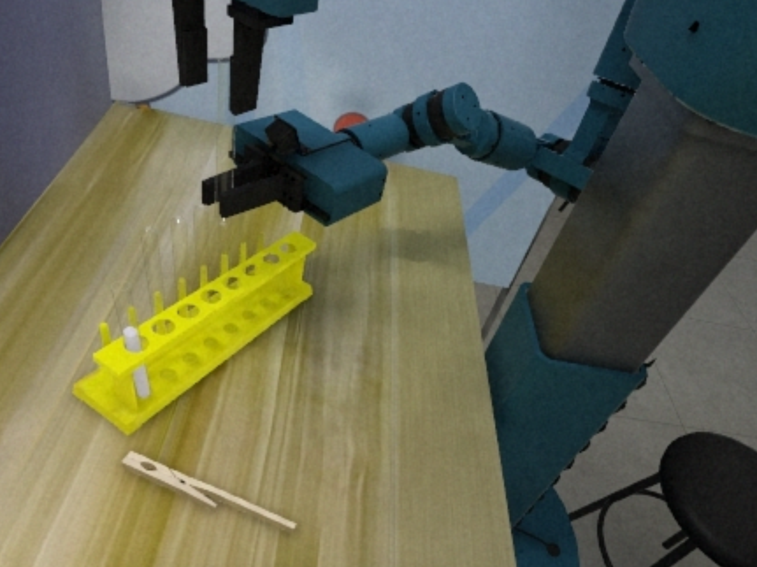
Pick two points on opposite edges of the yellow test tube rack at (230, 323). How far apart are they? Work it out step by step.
Real size ≈ 30.4 cm
Opposite edges: (85, 401), (302, 235)
Size in the image = √((302 − 85)² + (401 − 235)²) = 273 px
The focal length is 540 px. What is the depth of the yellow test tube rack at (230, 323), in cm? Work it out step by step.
Depth = focal length × real size ÷ size in the image = 540 × 30.4 ÷ 273 = 60.1 cm
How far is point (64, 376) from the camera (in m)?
0.572
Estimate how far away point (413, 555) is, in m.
0.531
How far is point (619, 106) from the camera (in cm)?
77.2
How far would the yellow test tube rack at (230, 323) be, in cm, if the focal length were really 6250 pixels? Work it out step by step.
Depth = focal length × real size ÷ size in the image = 6250 × 30.4 ÷ 273 = 696.0 cm
